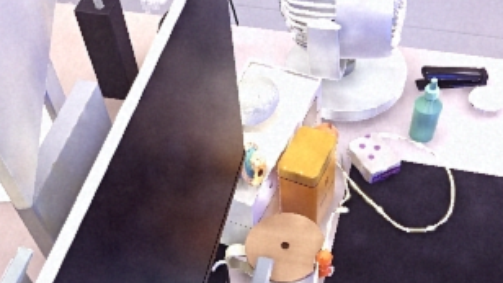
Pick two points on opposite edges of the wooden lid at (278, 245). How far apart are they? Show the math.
True size ≈ 9.3 cm
Edge pixels: (246, 235), (314, 258)
Size in pixels = √((314 − 246)² + (258 − 235)²) = 72 px
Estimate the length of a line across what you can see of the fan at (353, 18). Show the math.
True size ≈ 17.0 cm
Edge pixels: (284, 18), (402, 18)
Size in pixels = 402 − 284 = 118 px
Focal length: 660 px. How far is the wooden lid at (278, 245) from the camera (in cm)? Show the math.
Depth = focal length × true size ÷ size in pixels = 660 × 9.3 ÷ 72 = 85.3 cm
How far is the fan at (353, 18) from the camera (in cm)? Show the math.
Depth = focal length × true size ÷ size in pixels = 660 × 17.0 ÷ 118 = 95.1 cm
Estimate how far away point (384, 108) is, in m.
1.068
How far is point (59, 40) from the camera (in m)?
1.191
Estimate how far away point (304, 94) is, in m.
0.954
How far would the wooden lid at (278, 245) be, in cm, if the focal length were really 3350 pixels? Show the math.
Depth = focal length × true size ÷ size in pixels = 3350 × 9.3 ÷ 72 = 432.7 cm
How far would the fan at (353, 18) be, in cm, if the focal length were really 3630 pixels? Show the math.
Depth = focal length × true size ÷ size in pixels = 3630 × 17.0 ÷ 118 = 523.0 cm
